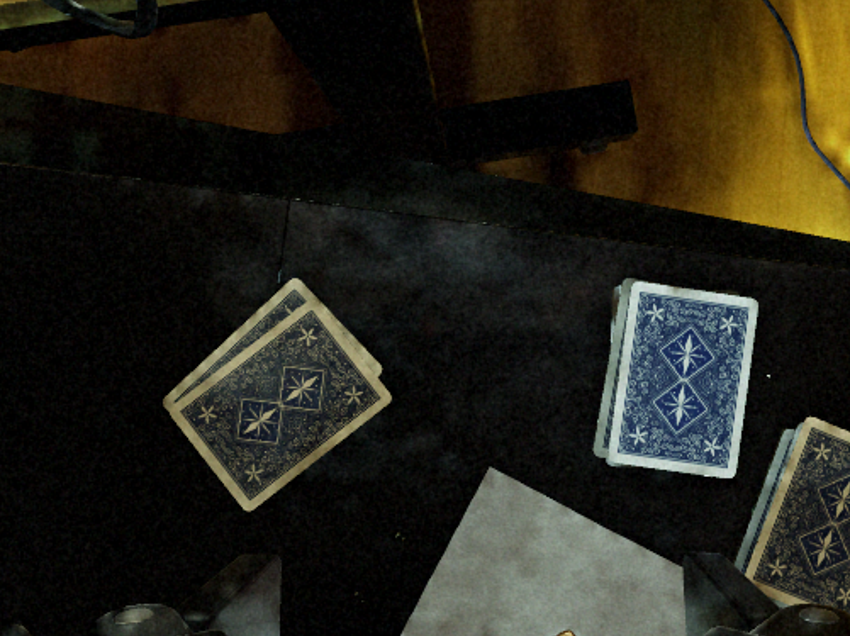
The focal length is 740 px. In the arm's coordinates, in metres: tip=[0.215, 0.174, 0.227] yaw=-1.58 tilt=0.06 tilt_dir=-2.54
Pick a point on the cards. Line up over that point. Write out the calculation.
Cards: at (257, 431)
Where the gripper would land: (480, 424)
Gap right in the image ≈ -0.108 m
Gap up in the image ≈ -0.002 m
Image right, in the arm's axes = (cos(yaw), sin(yaw)) = (cos(-1.58), sin(-1.58)) = (-0.009, -1.000)
Image up, in the arm's axes = (-sin(yaw), cos(yaw)) = (1.000, -0.009)
Move = gap right × image right + gap up × image up = -0.108 × (-0.009, -1.000) + (-0.002) × (1.000, -0.009) = (-0.001, 0.108) m
Goal = tip + move = (0.215, 0.174) + (-0.001, 0.108) = (0.214, 0.282) m
Distance to move = √((-0.001)² + 0.108²) = 0.108 m
Lined up before moving (within 0.02 m)? 0.108 ≥ 0.02, so no
